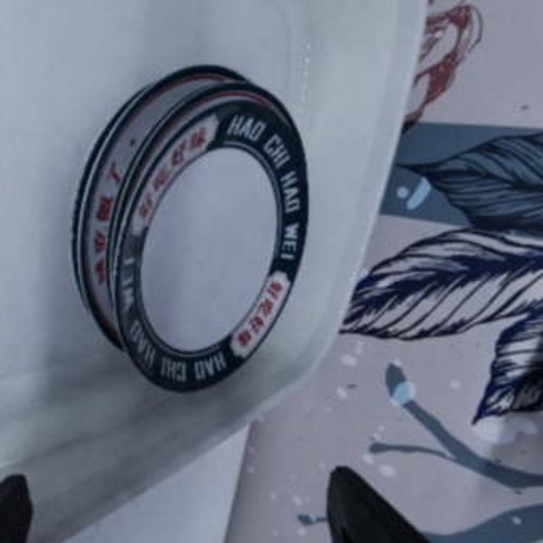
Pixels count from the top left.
> What distance is the point at x=206, y=379 from the camera at?
Options: 0.14 m | 0.47 m | 0.08 m | 0.26 m
0.26 m
> Taking the point at x=2, y=80 as the closer one, how much farther is the point at x=337, y=64?
Options: 0.42 m | 0.18 m | 0.12 m | 0.28 m
0.18 m
> If I'm looking through this camera, how far away is the green rimmed white plate at x=217, y=275?
Options: 0.26 m | 0.13 m | 0.36 m | 0.18 m
0.26 m
> Camera distance of the point at x=396, y=29?
Options: 1.06 m | 0.58 m | 0.32 m
0.32 m
> Need the camera-distance difference: the point at x=259, y=211 minus the point at x=194, y=285.
Options: 0.12 m | 0.04 m | 0.07 m | 0.20 m
0.04 m
> What's the depth to the point at x=27, y=444?
Options: 0.18 m | 0.26 m
0.18 m
